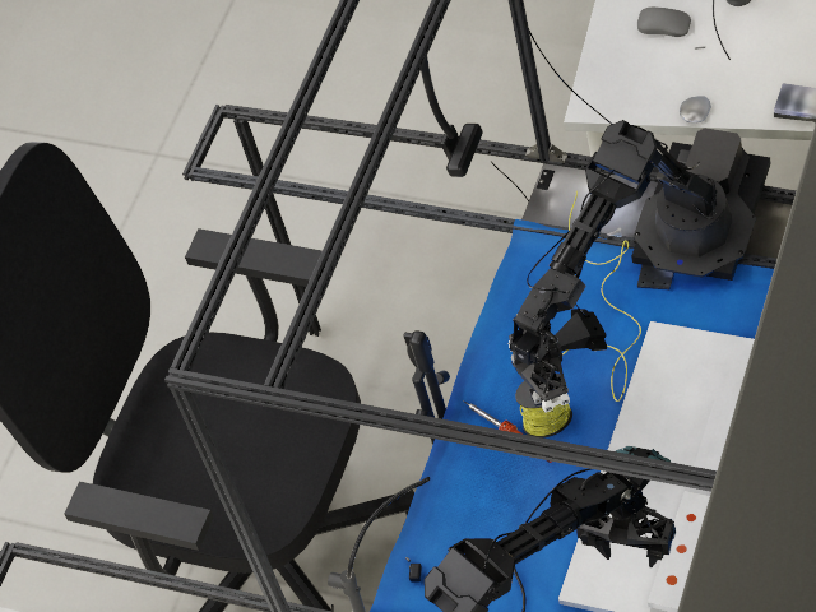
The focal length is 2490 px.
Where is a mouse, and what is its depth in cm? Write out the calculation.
Pixel: (673, 17)
Edges: (637, 19), (690, 24)
Size in the image = √((690 − 637)² + (24 − 19)²) = 53 px
Actual size ≈ 10.3 cm
Depth = focal length × actual size / size in the image = 2490 × 10.3 / 53 = 483.9 cm
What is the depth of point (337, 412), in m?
3.166
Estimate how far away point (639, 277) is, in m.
4.462
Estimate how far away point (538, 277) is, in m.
4.509
